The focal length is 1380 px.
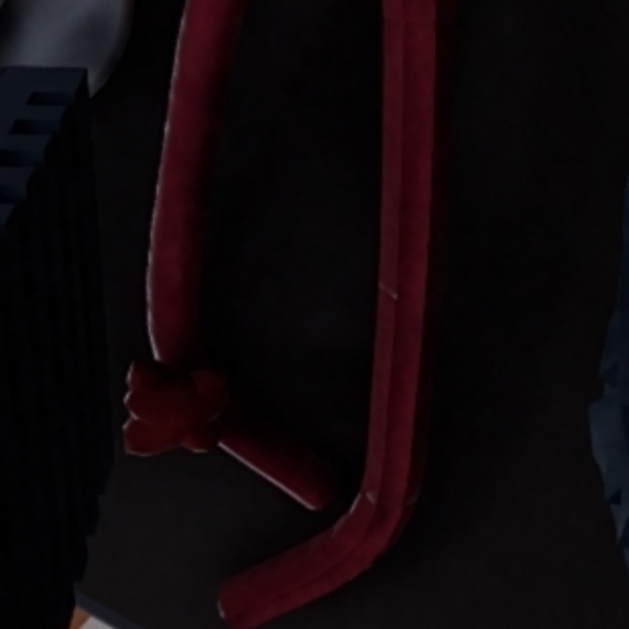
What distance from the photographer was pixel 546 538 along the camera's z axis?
138 mm

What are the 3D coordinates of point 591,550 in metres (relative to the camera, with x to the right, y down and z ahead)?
(0.028, 0.024, 0.138)

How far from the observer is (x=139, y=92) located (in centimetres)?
11.7

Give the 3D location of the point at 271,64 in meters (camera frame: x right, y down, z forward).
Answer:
(-0.003, -0.021, 0.116)

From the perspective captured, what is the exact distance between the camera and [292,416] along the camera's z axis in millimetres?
132

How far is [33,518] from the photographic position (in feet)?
0.200

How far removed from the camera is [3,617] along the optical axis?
2.16 inches

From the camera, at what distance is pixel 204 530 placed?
0.453ft

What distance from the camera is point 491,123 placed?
0.386 feet

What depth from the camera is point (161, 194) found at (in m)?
0.115

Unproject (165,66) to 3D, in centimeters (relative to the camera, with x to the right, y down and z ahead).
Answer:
(-1.2, -2.1, 11.6)

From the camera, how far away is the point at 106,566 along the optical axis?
14.0 cm
